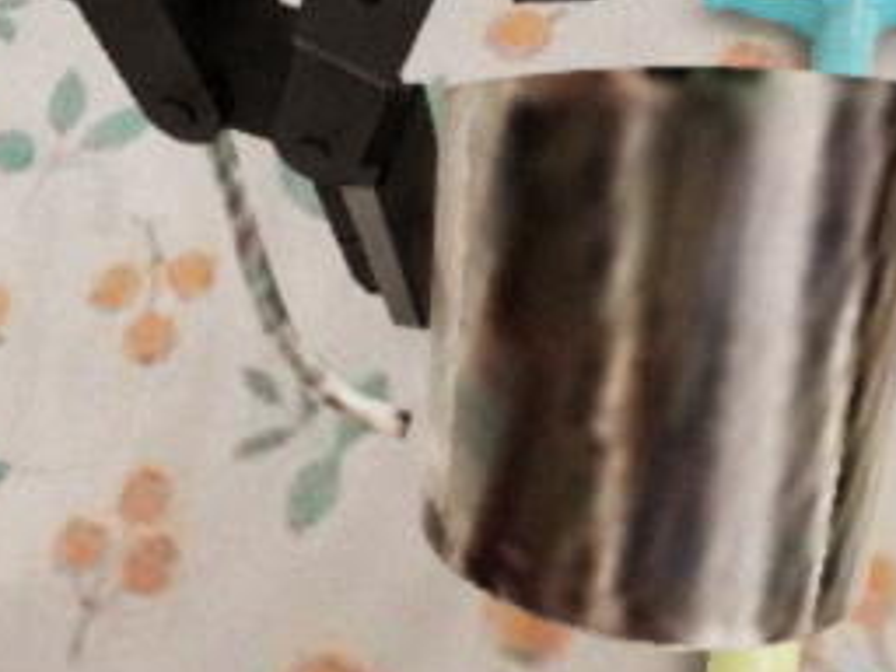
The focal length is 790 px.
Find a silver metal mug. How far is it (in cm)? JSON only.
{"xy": [747, 411], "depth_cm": 9.6}
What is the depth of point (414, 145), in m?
0.12
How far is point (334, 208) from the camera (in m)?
0.12
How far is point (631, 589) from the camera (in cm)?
10.4
